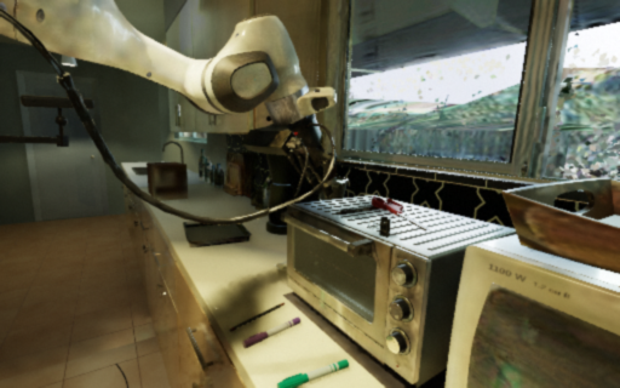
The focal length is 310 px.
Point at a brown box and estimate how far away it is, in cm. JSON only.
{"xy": [176, 176], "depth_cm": 201.6}
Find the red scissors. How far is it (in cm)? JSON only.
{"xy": [379, 203], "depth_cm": 75.0}
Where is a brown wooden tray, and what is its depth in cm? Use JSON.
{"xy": [583, 230], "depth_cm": 31.8}
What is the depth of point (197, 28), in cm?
182.9
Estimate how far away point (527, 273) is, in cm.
32.8
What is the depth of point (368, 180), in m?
1.194
